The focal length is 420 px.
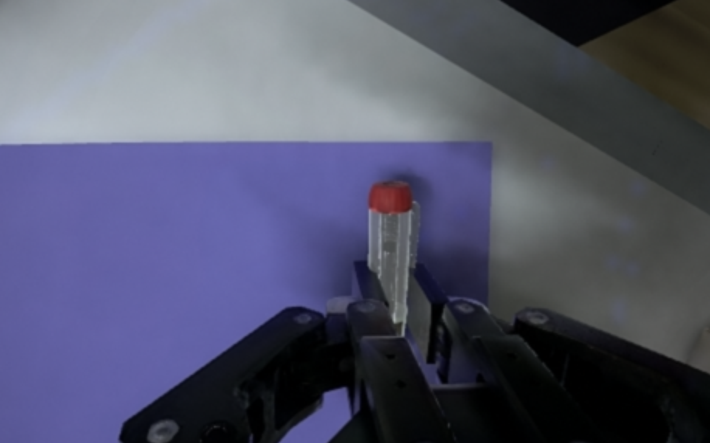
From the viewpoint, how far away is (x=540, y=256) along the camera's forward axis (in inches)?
7.41

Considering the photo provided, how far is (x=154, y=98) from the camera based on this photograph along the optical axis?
16.3 centimetres

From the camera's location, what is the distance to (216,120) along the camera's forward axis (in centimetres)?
16.6

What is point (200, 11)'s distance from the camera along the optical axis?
6.35 inches

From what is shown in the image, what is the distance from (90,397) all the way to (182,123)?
0.123 m

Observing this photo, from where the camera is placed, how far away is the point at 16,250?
16.1 centimetres

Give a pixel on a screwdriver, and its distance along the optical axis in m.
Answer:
(386, 206), 0.143 m

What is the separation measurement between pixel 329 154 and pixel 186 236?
0.067 meters

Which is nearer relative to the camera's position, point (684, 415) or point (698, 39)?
point (684, 415)

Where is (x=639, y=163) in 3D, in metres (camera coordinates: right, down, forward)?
(0.117, -0.024, 0.189)

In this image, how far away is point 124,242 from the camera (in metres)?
0.166

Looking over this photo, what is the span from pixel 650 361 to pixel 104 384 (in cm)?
19.0

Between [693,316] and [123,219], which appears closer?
[123,219]

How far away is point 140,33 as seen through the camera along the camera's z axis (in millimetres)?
159

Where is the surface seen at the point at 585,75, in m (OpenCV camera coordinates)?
(0.095, -0.061, 0.188)

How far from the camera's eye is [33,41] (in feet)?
0.509

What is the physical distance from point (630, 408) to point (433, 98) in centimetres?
12.1

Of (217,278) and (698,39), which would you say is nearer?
(217,278)
